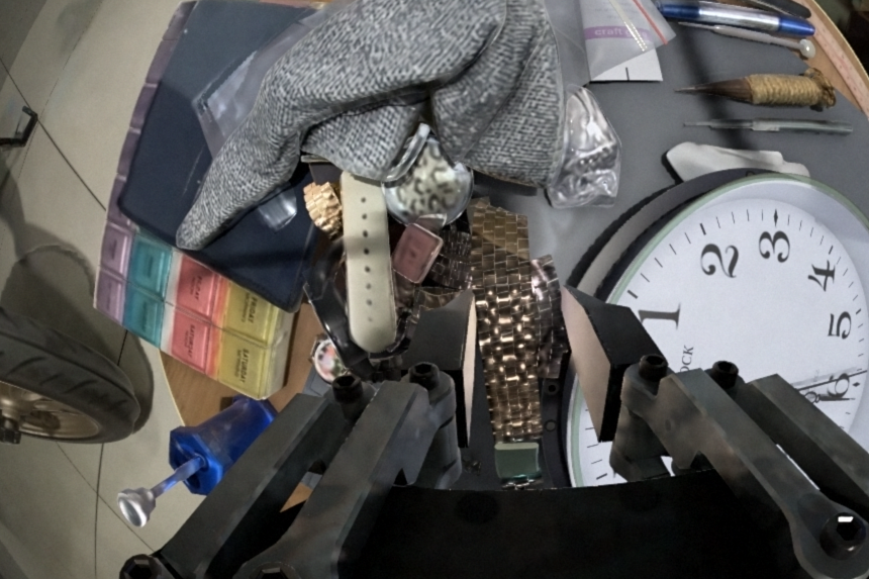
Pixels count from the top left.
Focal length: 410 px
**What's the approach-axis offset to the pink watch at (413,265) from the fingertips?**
3.9 cm forward.

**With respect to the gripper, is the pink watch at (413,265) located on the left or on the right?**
Going by the photo, left.

